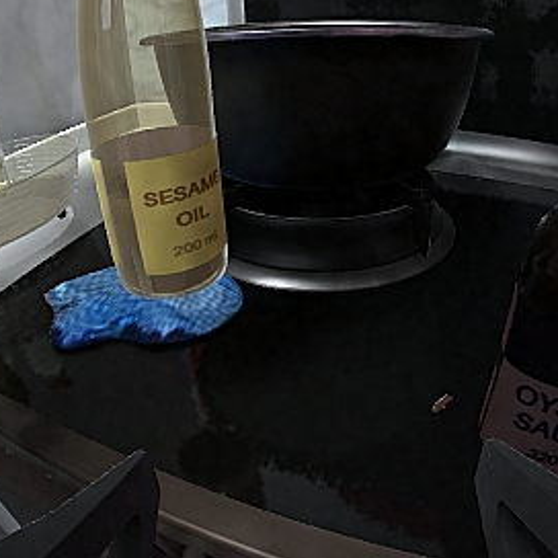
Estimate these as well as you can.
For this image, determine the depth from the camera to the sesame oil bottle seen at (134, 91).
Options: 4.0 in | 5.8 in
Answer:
5.8 in
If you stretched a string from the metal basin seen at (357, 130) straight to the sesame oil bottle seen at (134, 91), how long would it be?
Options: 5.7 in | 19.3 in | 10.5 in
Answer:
5.7 in
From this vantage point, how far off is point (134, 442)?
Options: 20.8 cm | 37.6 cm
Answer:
20.8 cm
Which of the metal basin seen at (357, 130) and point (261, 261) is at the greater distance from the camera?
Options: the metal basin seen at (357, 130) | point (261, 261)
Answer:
point (261, 261)
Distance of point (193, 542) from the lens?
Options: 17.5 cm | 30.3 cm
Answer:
17.5 cm
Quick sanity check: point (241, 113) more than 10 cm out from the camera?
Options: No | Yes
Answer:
Yes
